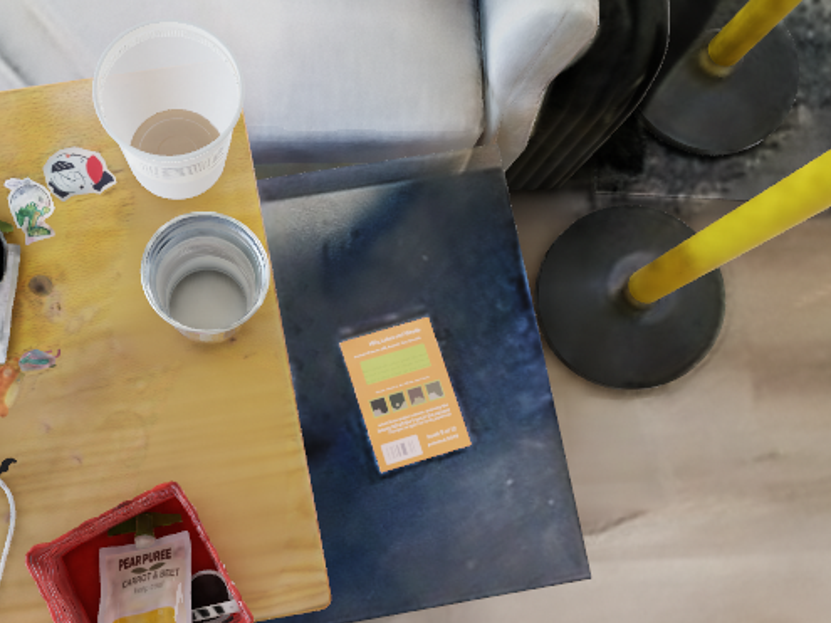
The estimated width of the translucent plastic container is 12 cm.
At full length, the orange book measures close to 19 cm.
Side to side, the width of the silver can is about 10 cm.
Edge to edge, the orange book spans 13 cm.
The range from the camera to the barrier post seen at [647, 328] is 184 cm.
Seen from the camera, the translucent plastic container lies at a depth of 90 cm.
